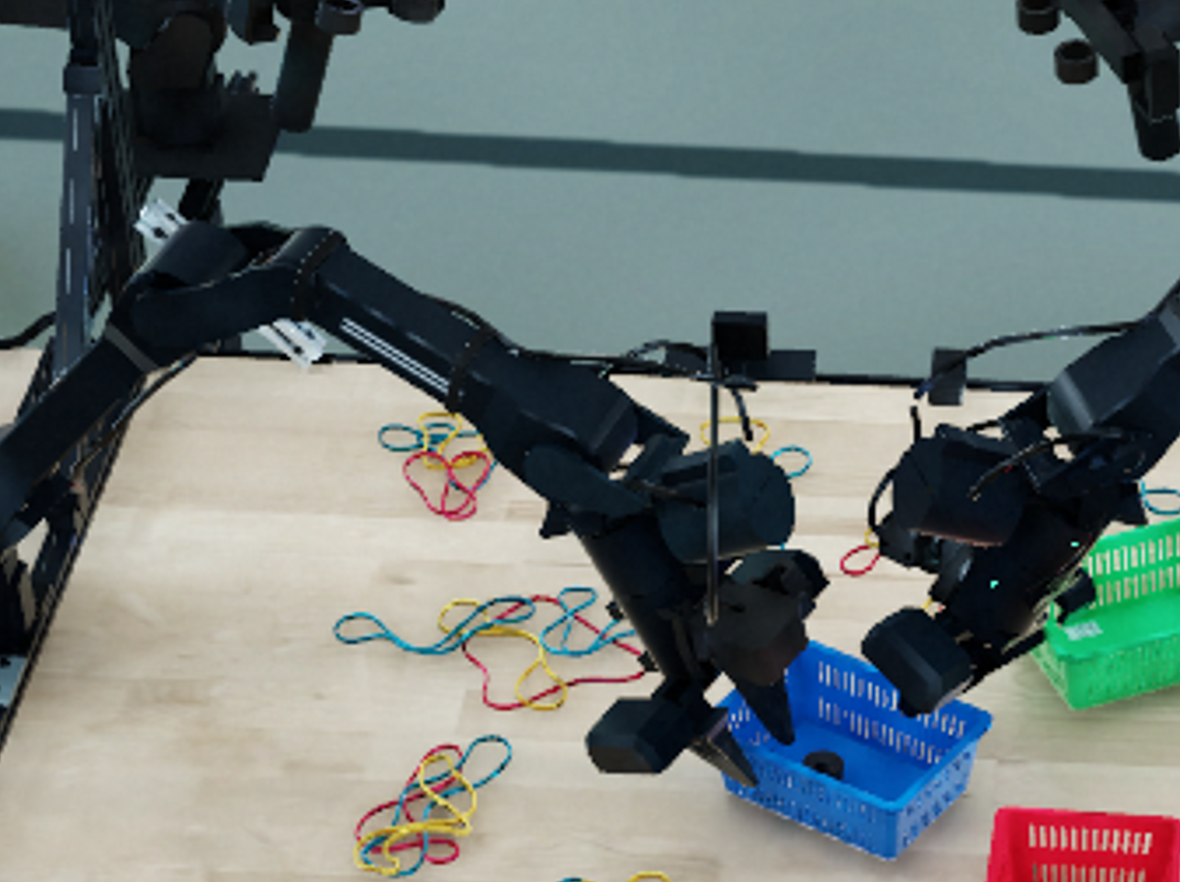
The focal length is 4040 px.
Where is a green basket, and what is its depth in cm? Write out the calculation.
Location: (1115, 635)
Edge pixels: (1127, 532), (1168, 685)
Size in the image = √((1168 - 1127)² + (685 - 532)²) = 158 px
Real size ≈ 11.1 cm
Depth = focal length · real size / size in the image = 4040 · 11.1 / 158 = 283.8 cm
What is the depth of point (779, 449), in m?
2.855
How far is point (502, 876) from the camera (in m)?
2.499
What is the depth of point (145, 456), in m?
2.840
